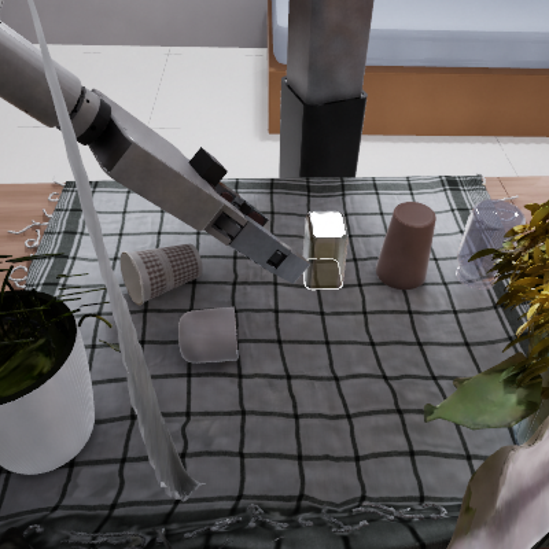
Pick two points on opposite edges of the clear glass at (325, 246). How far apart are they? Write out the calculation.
Actual span ≈ 11.1 cm
Endpoints: (325, 211), (325, 289)
Apparent span = 289 − 211 = 78 px
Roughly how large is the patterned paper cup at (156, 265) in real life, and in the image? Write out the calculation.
Actual span ≈ 11.2 cm
Endpoints: (124, 282), (195, 247)
Apparent span = √((195 − 124)² + (282 − 247)²) = 79 px
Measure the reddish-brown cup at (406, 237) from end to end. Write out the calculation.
Actual span ≈ 12.6 cm
Endpoints: (398, 289), (413, 201)
Apparent span = √((413 − 398)² + (289 − 201)²) = 89 px
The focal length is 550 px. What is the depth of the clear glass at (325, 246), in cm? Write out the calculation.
Distance from the camera = focal length × actual span ÷ apparent span = 550 × 11.1 ÷ 78 = 78.3 cm
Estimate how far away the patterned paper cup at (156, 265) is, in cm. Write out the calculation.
Distance from the camera = focal length × actual span ÷ apparent span = 550 × 11.2 ÷ 79 = 78.0 cm
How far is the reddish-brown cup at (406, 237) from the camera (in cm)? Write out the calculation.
Distance from the camera = focal length × actual span ÷ apparent span = 550 × 12.6 ÷ 89 = 77.9 cm
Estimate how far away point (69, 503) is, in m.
0.559
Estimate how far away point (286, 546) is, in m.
0.500
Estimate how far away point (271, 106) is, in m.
2.411
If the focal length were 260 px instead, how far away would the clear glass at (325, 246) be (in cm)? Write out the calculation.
Distance from the camera = focal length × actual span ÷ apparent span = 260 × 11.1 ÷ 78 = 37.0 cm
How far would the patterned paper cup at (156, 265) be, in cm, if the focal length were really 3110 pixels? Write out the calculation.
Distance from the camera = focal length × actual span ÷ apparent span = 3110 × 11.2 ÷ 79 = 440.9 cm
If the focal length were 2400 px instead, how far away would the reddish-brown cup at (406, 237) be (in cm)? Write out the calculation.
Distance from the camera = focal length × actual span ÷ apparent span = 2400 × 12.6 ÷ 89 = 339.8 cm
